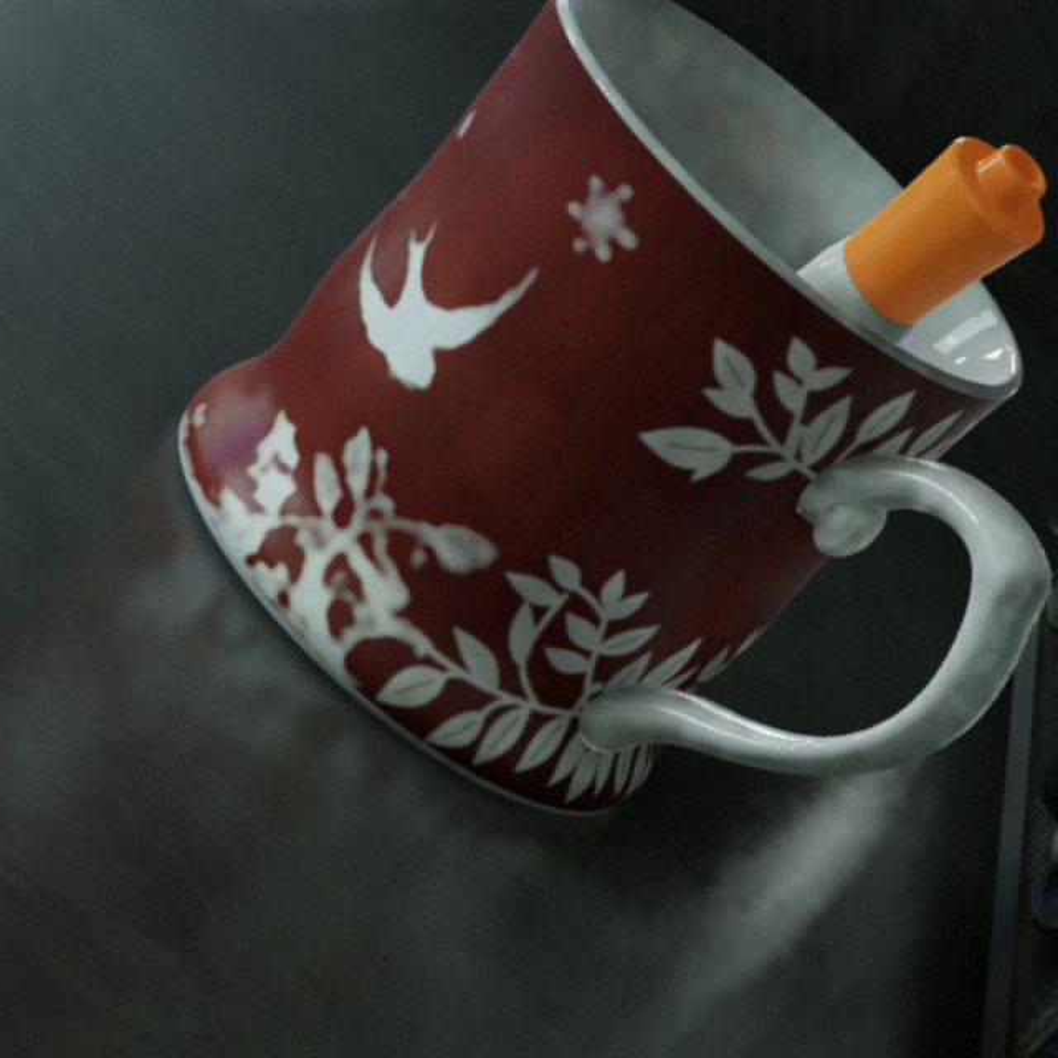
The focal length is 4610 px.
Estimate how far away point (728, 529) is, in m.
0.67
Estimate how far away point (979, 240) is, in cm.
64.3
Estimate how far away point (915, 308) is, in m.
0.66
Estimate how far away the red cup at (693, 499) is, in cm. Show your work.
Actual span ≈ 11.7 cm
Endpoints: (378, 216), (958, 736)
Span in pixels = √((958 − 378)² + (736 − 216)²) = 779 px
Depth = focal length × actual span / span in pixels = 4610 × 11.7 / 779 = 69.2 cm
